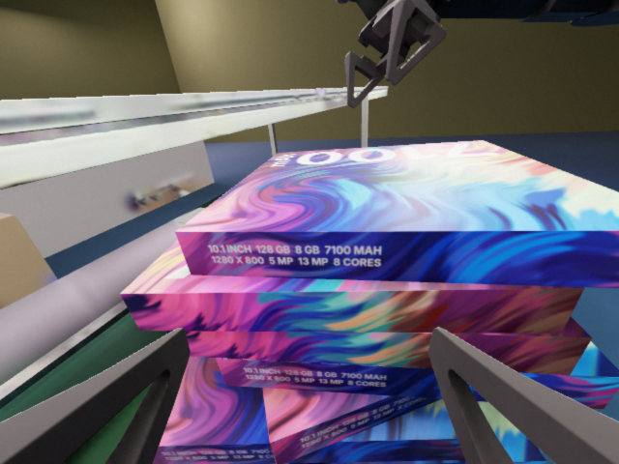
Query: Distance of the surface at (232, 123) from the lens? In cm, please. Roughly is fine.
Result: About 40 centimetres.
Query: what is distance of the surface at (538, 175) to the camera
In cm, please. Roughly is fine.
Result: About 21 centimetres.
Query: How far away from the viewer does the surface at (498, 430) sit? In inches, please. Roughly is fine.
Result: About 9 inches.
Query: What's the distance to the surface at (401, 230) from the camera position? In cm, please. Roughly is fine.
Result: About 15 centimetres.
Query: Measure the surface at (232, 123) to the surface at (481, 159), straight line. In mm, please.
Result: About 341 millimetres.
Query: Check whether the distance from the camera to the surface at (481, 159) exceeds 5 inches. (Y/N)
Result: Y.
